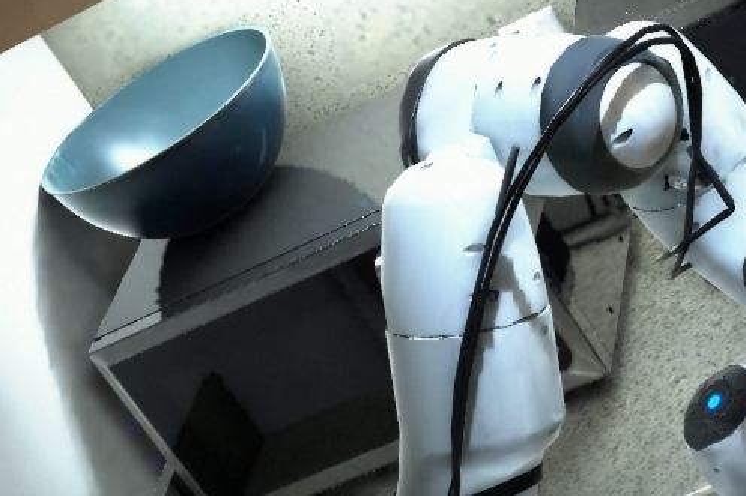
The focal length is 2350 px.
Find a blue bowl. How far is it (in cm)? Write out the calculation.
Position in the image: (217, 124)
Edge pixels: (78, 216), (283, 79)
Span in pixels = √((283 - 78)² + (216 - 79)²) = 247 px
True span ≈ 26.1 cm
Depth = focal length · true span / span in pixels = 2350 · 26.1 / 247 = 248.3 cm
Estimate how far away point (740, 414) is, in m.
1.740
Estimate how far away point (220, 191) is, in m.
2.460
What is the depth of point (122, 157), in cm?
265.4
